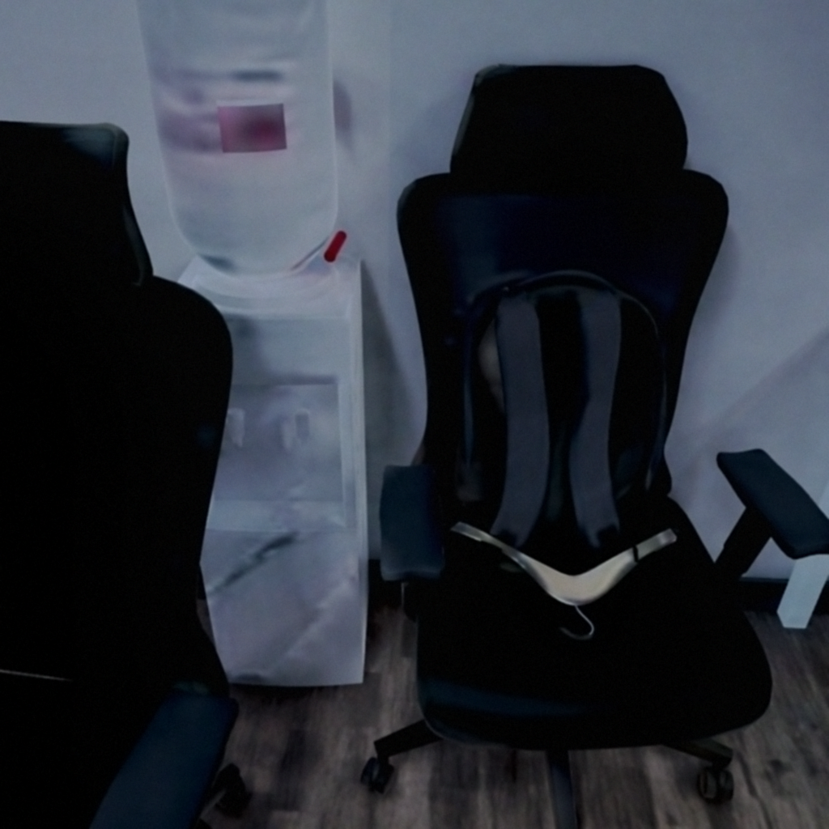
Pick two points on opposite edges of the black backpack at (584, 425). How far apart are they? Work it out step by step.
Actual size ≈ 33.4 cm
Edges: (463, 411), (664, 435)
Size in pixels = √((664 − 463)² + (435 − 411)²) = 202 px
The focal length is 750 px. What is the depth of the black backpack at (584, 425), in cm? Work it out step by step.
Distance = focal length × actual size ÷ size in pixels = 750 × 33.4 ÷ 202 = 124.0 cm
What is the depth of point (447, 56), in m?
1.180
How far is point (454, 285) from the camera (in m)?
1.215
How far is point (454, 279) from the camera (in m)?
1.212
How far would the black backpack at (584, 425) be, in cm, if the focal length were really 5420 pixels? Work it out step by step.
Distance = focal length × actual size ÷ size in pixels = 5420 × 33.4 ÷ 202 = 896.2 cm
